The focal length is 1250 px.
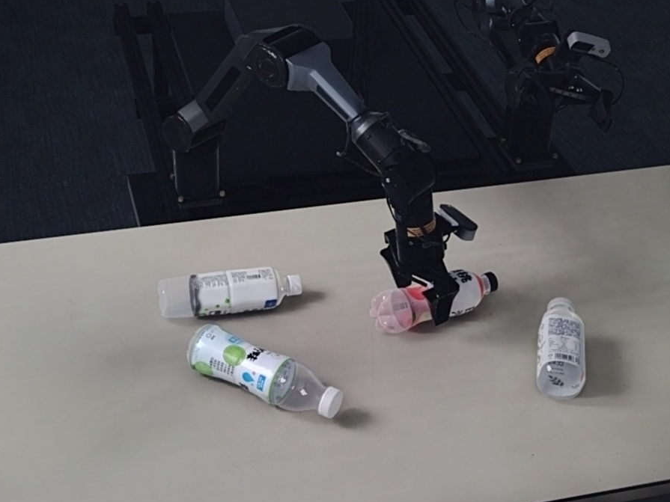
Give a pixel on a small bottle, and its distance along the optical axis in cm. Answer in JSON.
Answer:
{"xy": [555, 370], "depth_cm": 174.2}

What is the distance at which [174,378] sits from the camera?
5.817 feet

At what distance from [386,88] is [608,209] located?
1.826 ft

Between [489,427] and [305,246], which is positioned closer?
[489,427]

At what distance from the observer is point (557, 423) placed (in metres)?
1.74

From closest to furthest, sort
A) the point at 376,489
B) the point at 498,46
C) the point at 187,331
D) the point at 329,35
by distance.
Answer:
the point at 376,489, the point at 187,331, the point at 498,46, the point at 329,35

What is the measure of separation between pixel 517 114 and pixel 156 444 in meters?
0.90

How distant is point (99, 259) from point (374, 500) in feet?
2.11

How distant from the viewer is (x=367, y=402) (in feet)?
5.76

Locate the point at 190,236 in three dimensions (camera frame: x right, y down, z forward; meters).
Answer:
(-0.236, -0.024, 2.046)

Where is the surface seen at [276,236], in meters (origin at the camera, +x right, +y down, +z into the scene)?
(-0.096, -0.025, 2.059)

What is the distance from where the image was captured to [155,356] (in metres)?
1.81

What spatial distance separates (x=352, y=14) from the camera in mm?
2762

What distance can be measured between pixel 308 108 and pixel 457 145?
0.996 ft

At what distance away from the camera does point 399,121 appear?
2.40m

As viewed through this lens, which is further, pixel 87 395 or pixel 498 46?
pixel 498 46

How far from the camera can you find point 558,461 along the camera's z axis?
1.68 m

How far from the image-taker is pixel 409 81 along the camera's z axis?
2.53 meters
